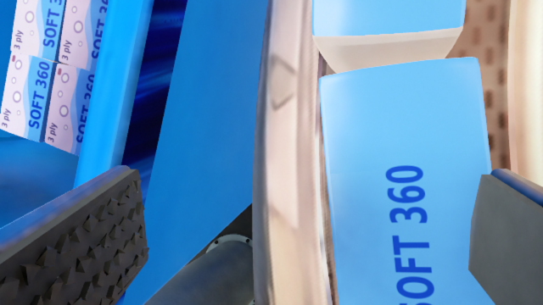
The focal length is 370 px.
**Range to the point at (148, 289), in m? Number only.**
0.306

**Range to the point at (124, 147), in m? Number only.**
0.188

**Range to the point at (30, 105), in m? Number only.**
0.560

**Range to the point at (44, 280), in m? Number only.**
0.057

